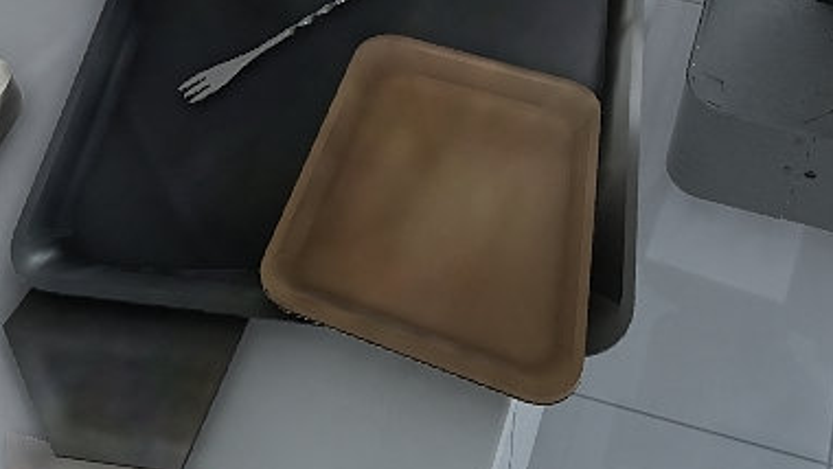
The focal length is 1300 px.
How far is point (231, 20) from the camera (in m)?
0.774
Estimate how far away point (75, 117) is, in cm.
71.4
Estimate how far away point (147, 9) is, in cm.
77.5
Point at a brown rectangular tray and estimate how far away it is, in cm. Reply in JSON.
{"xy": [468, 211], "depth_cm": 67.7}
